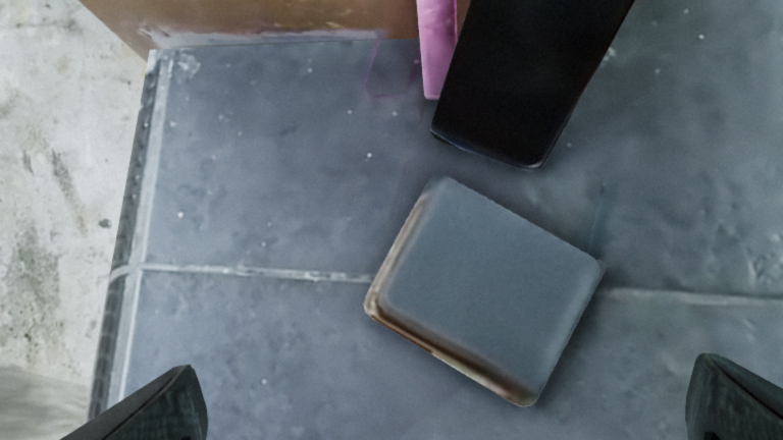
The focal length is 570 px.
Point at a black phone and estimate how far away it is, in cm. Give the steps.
Pixel: (545, 44)
Opposite edges: (456, 43), (587, 88)
Apparent size = sqrt((587 - 456)^2 + (88 - 43)^2) = 139 px
True size: about 6.8 cm
Depth = focal length * true size / apparent size = 570 * 6.8 / 139 = 27.9 cm
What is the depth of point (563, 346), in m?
0.295
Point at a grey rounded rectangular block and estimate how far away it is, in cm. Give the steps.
Pixel: (509, 328)
Opposite edges: (394, 242), (569, 338)
Apparent size = sqrt((569 - 394)^2 + (338 - 242)^2) = 200 px
True size: about 10.5 cm
Depth = focal length * true size / apparent size = 570 * 10.5 / 200 = 29.9 cm
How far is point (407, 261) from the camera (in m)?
0.312
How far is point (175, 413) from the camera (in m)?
0.091
